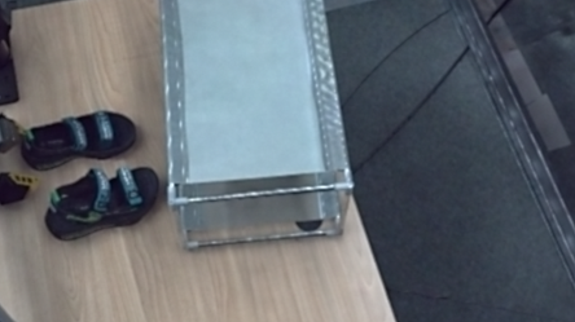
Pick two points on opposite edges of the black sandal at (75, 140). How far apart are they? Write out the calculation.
Physical size ≈ 18.9 cm
Edge pixels: (20, 151), (135, 129)
Size in the image = √((135 − 20)² + (151 − 129)²) = 117 px
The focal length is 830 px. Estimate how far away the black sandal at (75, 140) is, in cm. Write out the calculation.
Distance = focal length × physical size / size in the image = 830 × 18.9 / 117 = 134.1 cm
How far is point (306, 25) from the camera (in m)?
1.365
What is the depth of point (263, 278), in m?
1.360
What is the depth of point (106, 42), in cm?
152.8
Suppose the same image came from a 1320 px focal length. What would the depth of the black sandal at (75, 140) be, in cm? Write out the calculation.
Distance = focal length × physical size / size in the image = 1320 × 18.9 / 117 = 213.2 cm
